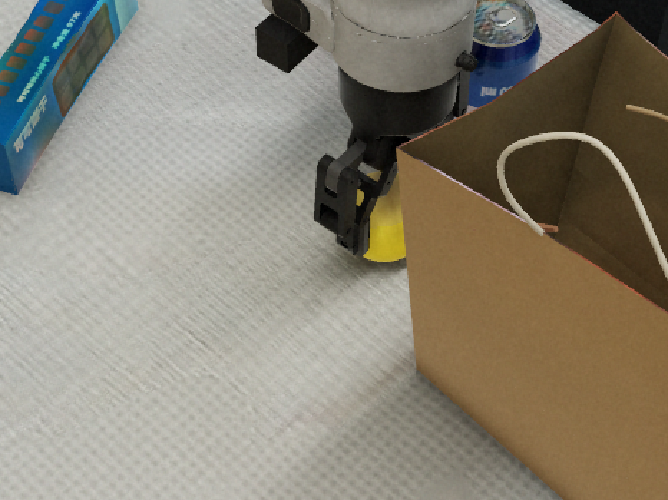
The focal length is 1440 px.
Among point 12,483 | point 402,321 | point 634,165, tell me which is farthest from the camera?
point 402,321

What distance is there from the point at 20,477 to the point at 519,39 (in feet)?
1.461

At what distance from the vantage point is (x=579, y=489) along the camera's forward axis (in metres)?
0.873

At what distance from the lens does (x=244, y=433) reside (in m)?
0.938

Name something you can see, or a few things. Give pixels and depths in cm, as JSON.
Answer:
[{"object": "brown paper bag", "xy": [612, 264], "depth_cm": 90.7}, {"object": "blue box", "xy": [55, 53], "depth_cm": 107.2}]

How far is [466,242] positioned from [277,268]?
0.291 m

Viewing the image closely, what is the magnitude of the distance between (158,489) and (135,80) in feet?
1.167

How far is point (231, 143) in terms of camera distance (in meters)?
1.086

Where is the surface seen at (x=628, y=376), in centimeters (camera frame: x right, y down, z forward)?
(14.8, 6.3, 72.3)

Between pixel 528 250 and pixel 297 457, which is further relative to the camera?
pixel 297 457

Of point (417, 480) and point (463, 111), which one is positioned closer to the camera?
point (417, 480)

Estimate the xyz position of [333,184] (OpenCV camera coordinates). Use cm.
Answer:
(0.0, -4.1, 90.0)

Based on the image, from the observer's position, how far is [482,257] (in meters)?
0.747

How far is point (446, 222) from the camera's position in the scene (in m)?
0.745

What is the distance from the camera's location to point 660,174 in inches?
31.86

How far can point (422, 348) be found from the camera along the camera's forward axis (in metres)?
0.924

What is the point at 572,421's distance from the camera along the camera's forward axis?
2.671 ft

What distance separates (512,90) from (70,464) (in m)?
0.383
